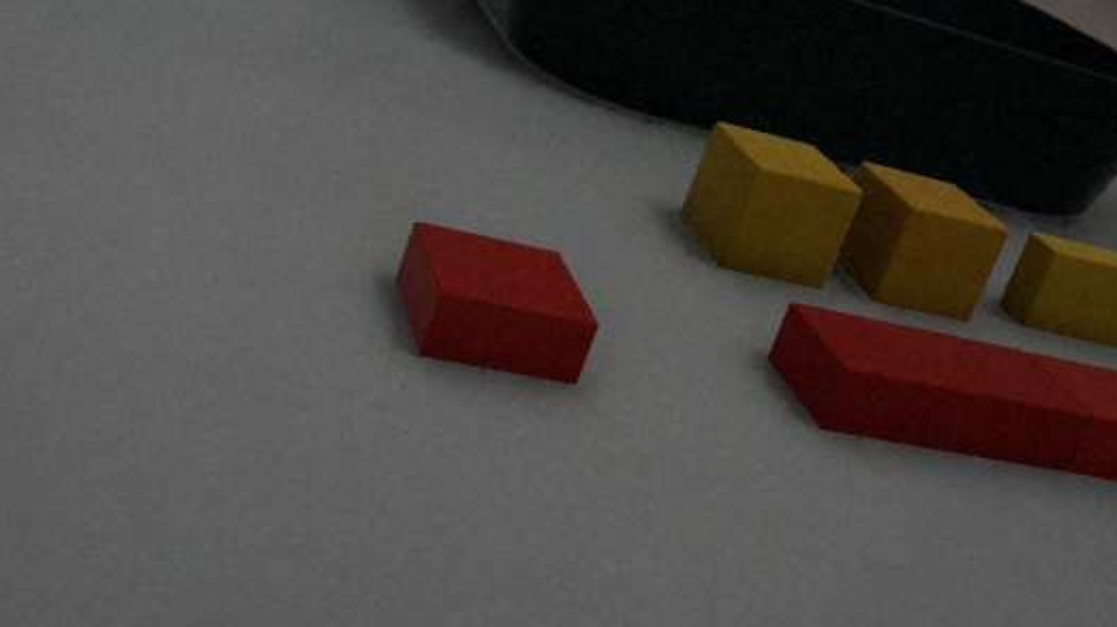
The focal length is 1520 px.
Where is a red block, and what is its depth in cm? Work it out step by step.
Position in the image: (1032, 426)
Endpoints: (766, 357), (1086, 424)
Span in pixels = √((1086 - 766)² + (424 - 357)²) = 327 px
True span ≈ 6.5 cm
Depth = focal length × true span / span in pixels = 1520 × 6.5 / 327 = 30.2 cm
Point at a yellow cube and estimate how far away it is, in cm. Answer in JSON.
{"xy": [906, 255], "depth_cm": 36.5}
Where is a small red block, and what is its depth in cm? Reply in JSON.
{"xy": [516, 326], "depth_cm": 26.0}
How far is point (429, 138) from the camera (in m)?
0.37
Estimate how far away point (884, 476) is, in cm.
27.7
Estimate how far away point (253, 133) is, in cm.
33.1
